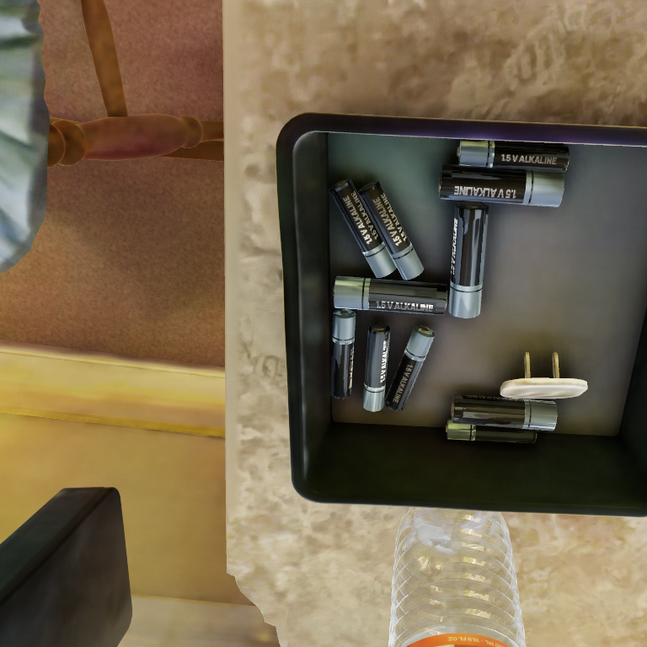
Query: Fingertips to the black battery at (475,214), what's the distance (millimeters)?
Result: ~177 millimetres
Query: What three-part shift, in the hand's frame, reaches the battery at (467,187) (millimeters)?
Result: Right: 19 millimetres / up: 47 millimetres / forward: 169 millimetres
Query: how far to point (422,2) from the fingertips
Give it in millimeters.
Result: ~211 millimetres
